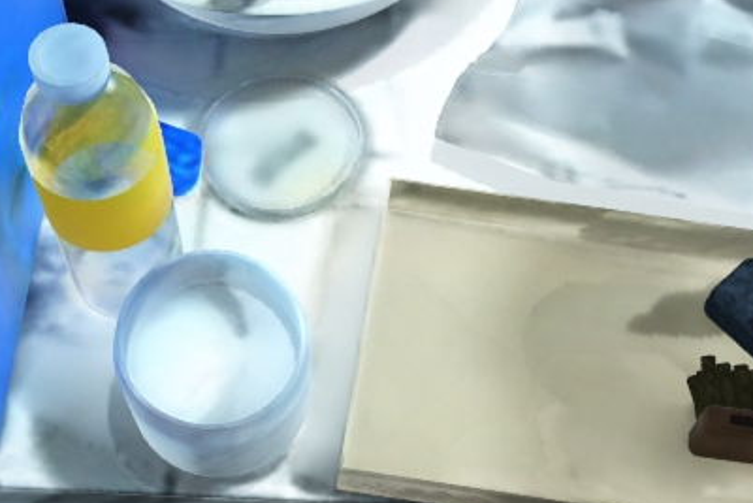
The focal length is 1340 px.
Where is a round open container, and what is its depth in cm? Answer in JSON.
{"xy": [192, 404], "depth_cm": 63.2}
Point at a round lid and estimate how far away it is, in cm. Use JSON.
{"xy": [266, 121], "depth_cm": 76.7}
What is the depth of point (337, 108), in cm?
77.4
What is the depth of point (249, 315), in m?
0.657
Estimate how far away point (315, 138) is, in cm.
76.2
